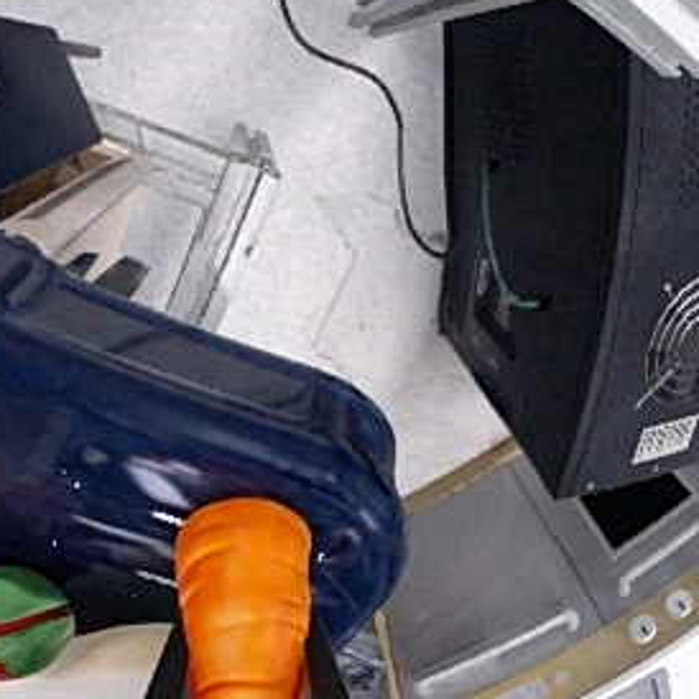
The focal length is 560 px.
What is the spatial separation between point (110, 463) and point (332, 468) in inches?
1.90

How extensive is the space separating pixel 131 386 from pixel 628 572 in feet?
1.91

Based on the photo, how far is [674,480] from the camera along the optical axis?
0.60 meters

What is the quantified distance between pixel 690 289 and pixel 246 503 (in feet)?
1.17

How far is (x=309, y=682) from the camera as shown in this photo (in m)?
0.09

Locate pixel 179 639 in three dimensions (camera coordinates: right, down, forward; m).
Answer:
(-0.029, 0.057, 0.095)

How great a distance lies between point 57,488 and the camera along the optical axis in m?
0.11

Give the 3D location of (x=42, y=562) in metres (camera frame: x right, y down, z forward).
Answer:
(-0.076, 0.060, 0.126)

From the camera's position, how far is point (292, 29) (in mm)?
509

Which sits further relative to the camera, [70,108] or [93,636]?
[70,108]

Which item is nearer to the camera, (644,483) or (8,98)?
(8,98)

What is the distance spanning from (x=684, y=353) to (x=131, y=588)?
39.3cm

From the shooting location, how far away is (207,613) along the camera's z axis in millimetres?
95

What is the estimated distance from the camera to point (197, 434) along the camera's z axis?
0.11m

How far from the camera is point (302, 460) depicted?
121mm

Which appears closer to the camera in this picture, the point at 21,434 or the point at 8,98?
the point at 21,434

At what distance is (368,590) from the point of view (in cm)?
14.4

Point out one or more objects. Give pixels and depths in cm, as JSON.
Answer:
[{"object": "dark blue oven door", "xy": [26, 116], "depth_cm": 17.9}, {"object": "carrot", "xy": [264, 580], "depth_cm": 10.2}]
